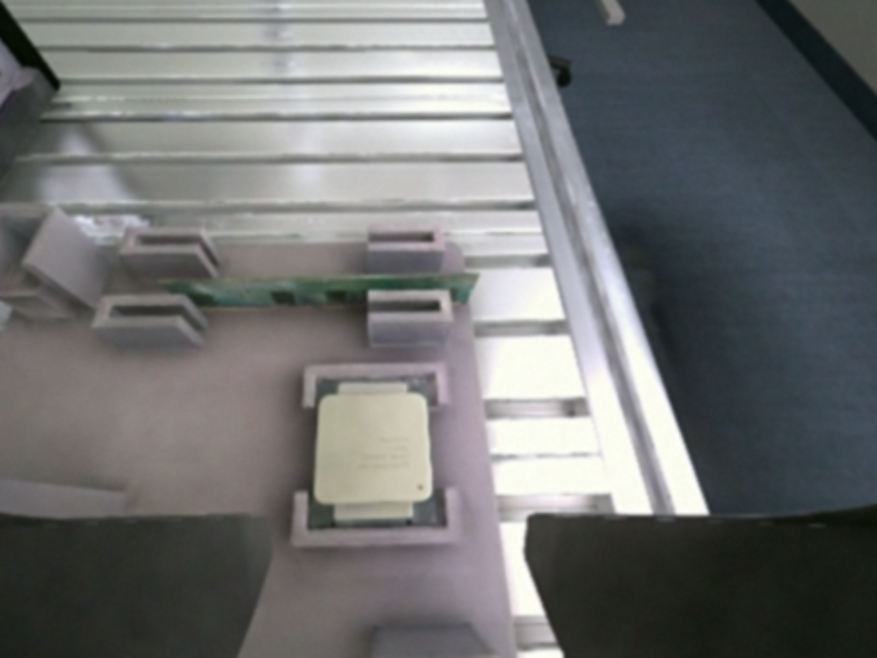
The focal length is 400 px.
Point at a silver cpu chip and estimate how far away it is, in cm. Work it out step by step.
Location: (347, 484)
Opposite edges: (372, 379), (372, 524)
Span in pixels = 524 - 379 = 145 px
Physical span ~ 5.2 cm
Distance = focal length * physical span / span in pixels = 400 * 5.2 / 145 = 14.3 cm
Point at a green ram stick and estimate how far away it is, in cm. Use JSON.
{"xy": [337, 289], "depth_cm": 17.6}
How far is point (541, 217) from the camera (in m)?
0.233
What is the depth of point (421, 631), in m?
0.127
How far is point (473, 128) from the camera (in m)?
0.268
